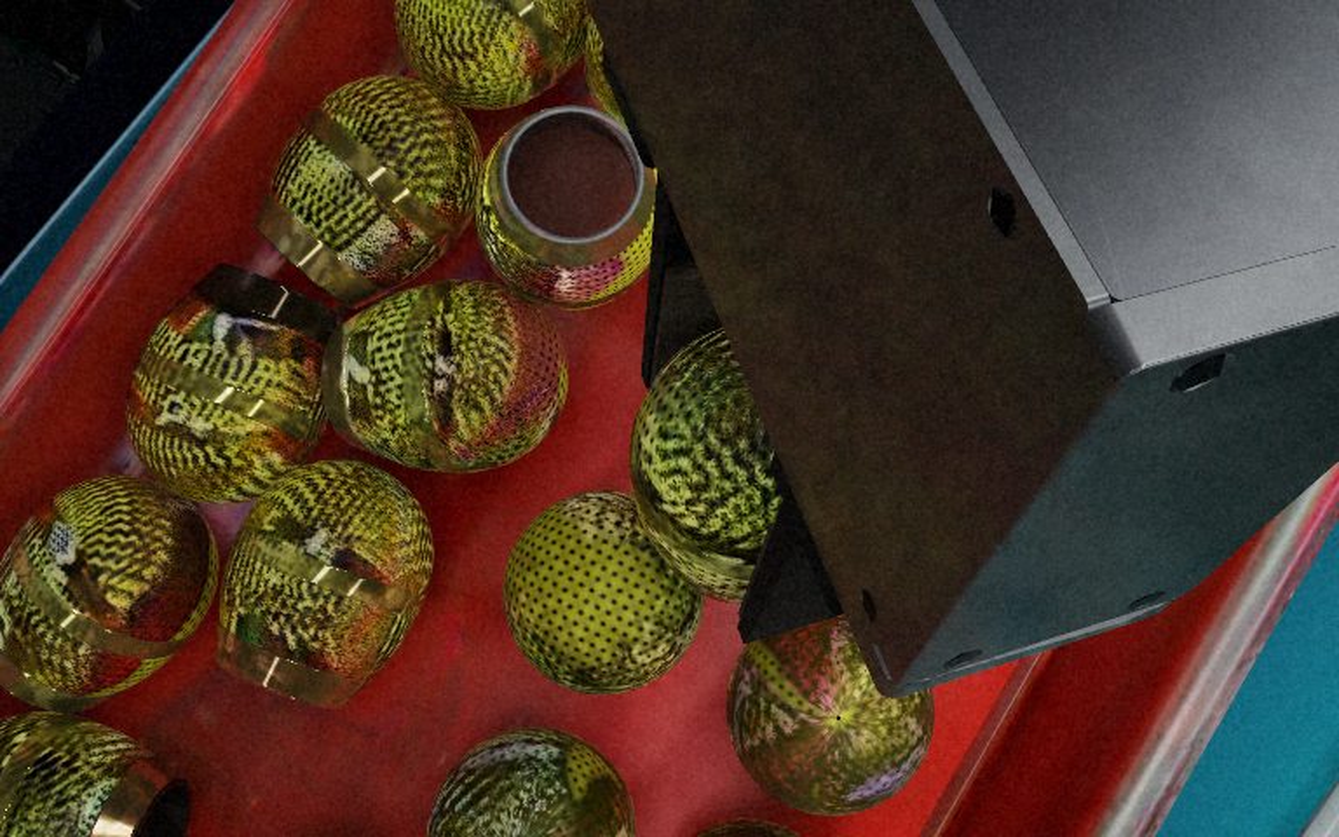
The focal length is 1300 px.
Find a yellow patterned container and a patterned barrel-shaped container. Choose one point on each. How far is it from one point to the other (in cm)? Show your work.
Yellow patterned container: pixel (501, 394), depth ≈ 34.4 cm
Patterned barrel-shaped container: pixel (326, 567), depth ≈ 33.7 cm
Gap across the image ≈ 6.3 cm
Depth gap = 34.4 − 33.7 = 0.7 cm
Total distance = √(gap across the image² + depth gap²) = √(6.3² + 0.7²) = 6.3 cm
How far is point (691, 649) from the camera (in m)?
0.38
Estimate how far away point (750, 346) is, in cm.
18.5
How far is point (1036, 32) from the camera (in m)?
0.12
